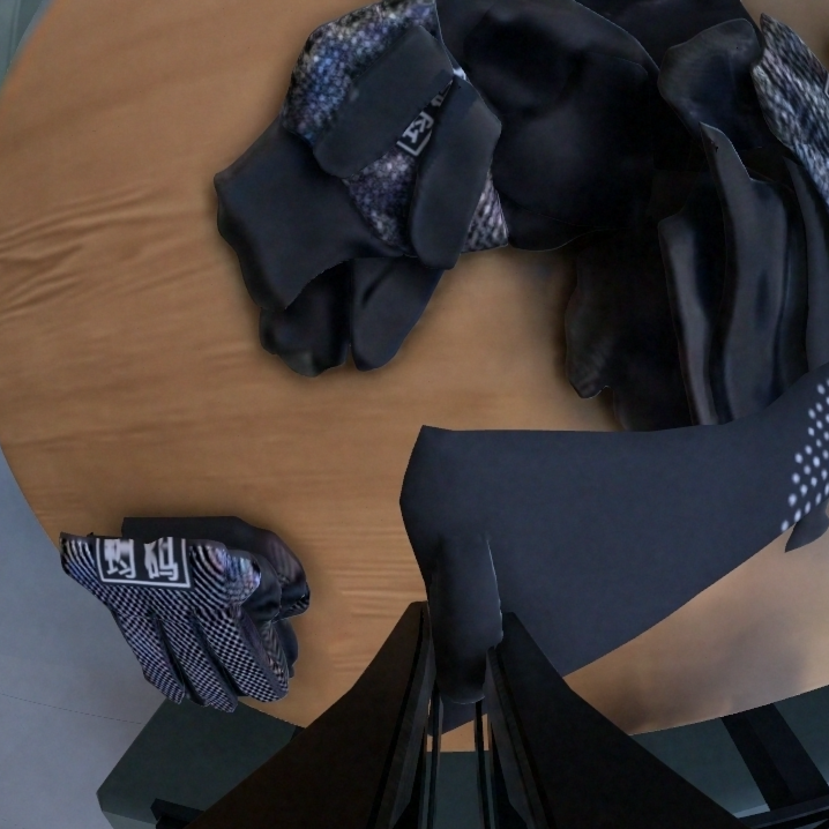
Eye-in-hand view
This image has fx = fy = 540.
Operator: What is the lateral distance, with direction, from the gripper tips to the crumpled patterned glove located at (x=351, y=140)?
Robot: left 1.5 inches
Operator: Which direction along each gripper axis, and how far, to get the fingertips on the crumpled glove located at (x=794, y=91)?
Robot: right 5.0 inches / up 5.2 inches / forward 4.1 inches
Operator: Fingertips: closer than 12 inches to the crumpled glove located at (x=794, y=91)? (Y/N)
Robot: Y
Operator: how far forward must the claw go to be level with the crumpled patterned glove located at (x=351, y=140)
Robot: approximately 5.7 inches
